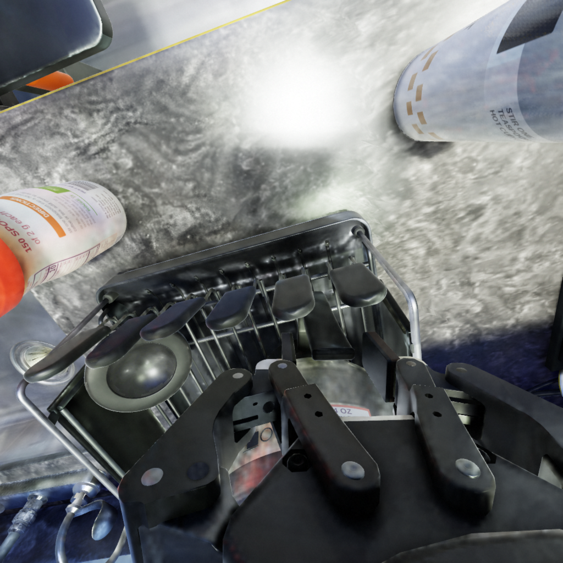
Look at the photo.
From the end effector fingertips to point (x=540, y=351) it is 424 mm.
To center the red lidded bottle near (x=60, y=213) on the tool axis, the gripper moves 198 mm left and 80 mm up.
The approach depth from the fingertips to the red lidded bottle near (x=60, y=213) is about 71 mm.
